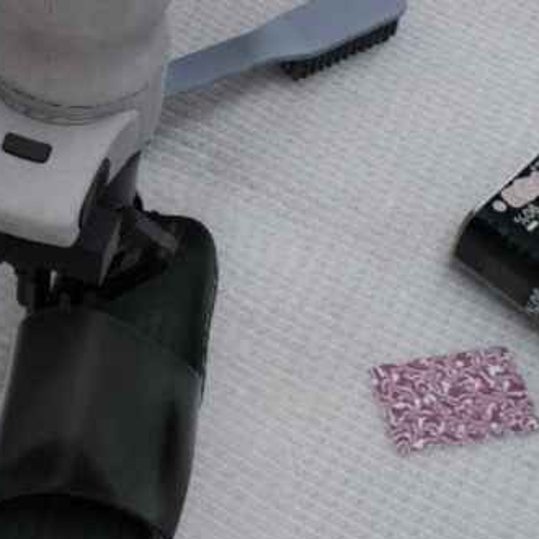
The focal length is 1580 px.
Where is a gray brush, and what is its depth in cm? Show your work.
Location: (286, 43)
Endpoints: (270, 19), (296, 81)
Size in pixels = √((296 - 270)² + (81 - 19)²) = 67 px
Real size ≈ 4.4 cm
Distance from the camera = focal length · real size / size in pixels = 1580 · 4.4 / 67 = 103.8 cm
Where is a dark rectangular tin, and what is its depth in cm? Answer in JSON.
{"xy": [533, 232], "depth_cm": 93.2}
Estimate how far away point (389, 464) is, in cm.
89.2
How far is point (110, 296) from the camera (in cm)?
84.0
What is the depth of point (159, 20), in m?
0.674
